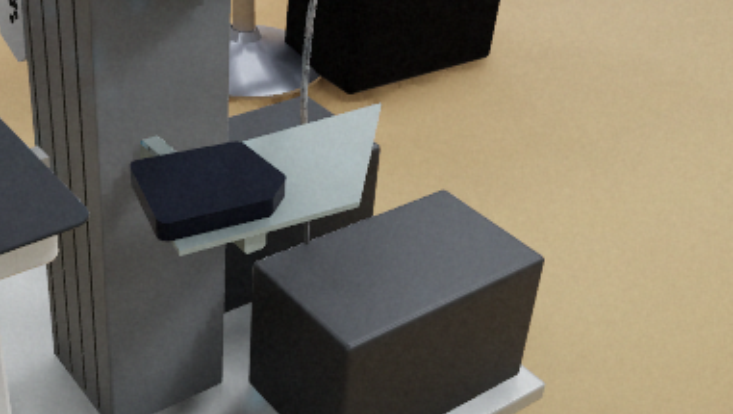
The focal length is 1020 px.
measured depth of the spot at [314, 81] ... 229 cm
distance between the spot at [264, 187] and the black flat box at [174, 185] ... 8 cm
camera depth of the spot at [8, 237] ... 51 cm
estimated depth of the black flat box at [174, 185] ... 94 cm
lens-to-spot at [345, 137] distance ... 109 cm
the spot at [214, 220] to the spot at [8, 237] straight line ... 41 cm
